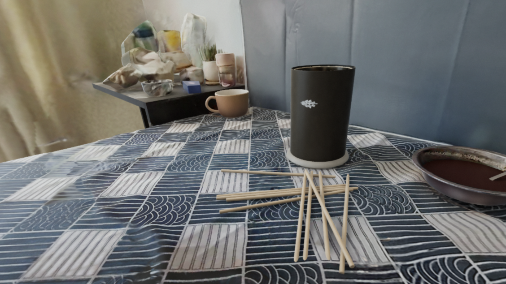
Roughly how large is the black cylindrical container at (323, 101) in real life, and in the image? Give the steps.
Physical span ≈ 19.9 cm
Edge pixels: (318, 168), (323, 64)
Span in pixels = sqrt((323 - 318)^2 + (168 - 64)^2) = 104 px
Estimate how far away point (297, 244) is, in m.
0.28
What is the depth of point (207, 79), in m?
0.93
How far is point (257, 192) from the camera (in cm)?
38.5
